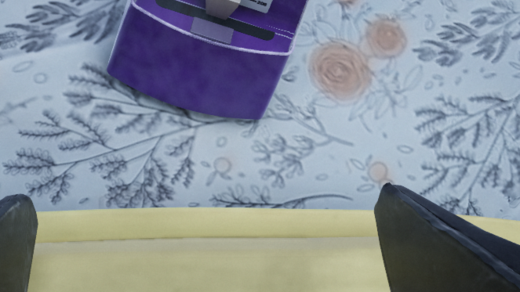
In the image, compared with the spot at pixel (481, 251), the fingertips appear higher.
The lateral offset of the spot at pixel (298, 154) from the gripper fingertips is 5.4 cm right.
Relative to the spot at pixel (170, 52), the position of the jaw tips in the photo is lower.
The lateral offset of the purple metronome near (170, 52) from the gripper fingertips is 1.6 cm left.
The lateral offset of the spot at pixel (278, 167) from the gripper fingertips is 4.1 cm right.
